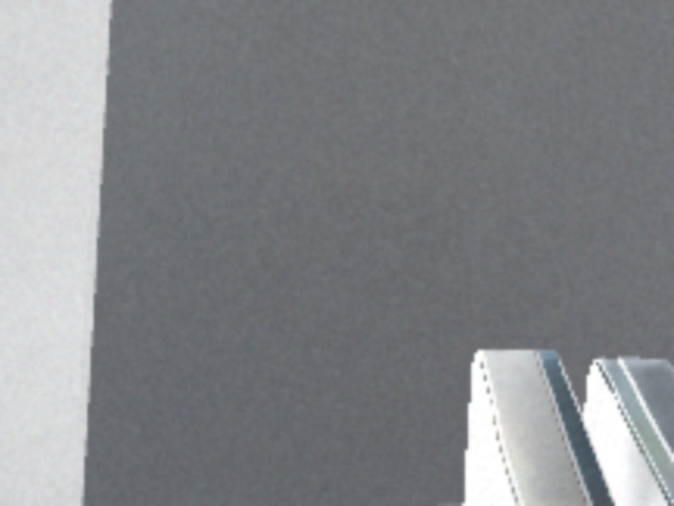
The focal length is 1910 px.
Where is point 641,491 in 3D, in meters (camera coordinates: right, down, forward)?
(0.024, 0.019, 0.149)

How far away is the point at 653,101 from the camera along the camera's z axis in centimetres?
185.2

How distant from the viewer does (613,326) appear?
75.71 inches

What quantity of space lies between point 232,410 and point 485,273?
0.283 meters

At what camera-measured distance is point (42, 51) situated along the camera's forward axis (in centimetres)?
141.1

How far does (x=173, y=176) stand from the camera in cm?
179.8

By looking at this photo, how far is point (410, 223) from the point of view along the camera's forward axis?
72.91 inches

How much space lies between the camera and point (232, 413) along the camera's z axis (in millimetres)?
1887

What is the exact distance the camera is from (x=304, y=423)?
190.3 cm

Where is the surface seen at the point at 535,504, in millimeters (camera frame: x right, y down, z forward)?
(14, 18, 138)

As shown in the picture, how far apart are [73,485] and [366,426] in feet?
1.495

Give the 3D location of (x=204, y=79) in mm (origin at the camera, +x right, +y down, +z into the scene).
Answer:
(-123, -160, 1773)

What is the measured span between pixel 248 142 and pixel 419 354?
28.1 centimetres

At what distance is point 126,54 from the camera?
175.3cm

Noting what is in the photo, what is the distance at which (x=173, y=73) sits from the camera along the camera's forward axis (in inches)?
69.53
